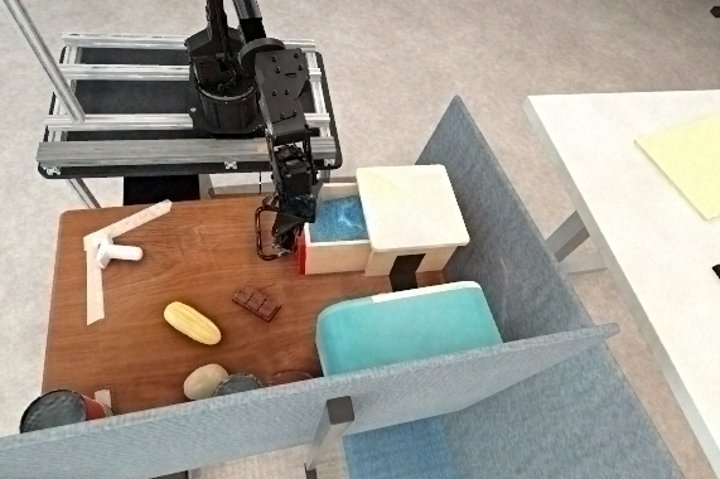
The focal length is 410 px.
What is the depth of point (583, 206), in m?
0.756
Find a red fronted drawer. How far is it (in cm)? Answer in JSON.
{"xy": [324, 255], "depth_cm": 61.1}
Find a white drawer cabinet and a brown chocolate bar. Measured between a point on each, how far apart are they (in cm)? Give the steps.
White drawer cabinet: pixel (410, 194), depth ≈ 63.0 cm
Brown chocolate bar: pixel (269, 306), depth ≈ 61.1 cm
Gap in the image plane ≈ 27.4 cm
Depth gap = 63.0 − 61.1 = 1.9 cm
Distance = √(gap in the image plane² + depth gap²) = √(27.4² + 1.9²) = 27.5 cm
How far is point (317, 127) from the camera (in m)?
0.840
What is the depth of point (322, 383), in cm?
30.0
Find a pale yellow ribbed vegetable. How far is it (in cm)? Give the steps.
Pixel: (194, 329)
Opposite edges: (166, 307), (220, 340)
Size in the image = √((220 − 166)² + (340 − 307)²) = 63 px
Physical size ≈ 8.6 cm
Distance = focal length × physical size ÷ size in the image = 410 × 8.6 ÷ 63 = 56.0 cm
